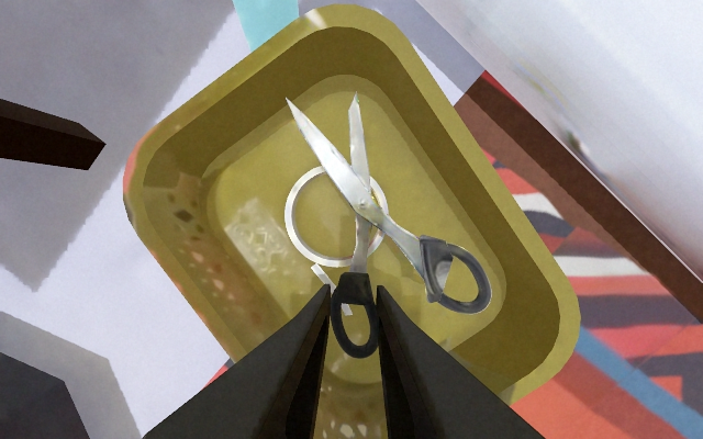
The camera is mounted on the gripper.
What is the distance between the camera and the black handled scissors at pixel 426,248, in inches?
about 3.9 inches
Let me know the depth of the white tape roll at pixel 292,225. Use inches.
about 6.3 inches
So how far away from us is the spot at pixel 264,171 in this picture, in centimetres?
about 16.8 centimetres
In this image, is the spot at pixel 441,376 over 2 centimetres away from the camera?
yes
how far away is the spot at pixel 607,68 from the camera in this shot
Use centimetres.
about 10.0 centimetres
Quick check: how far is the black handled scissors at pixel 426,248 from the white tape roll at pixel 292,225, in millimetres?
about 103 millimetres
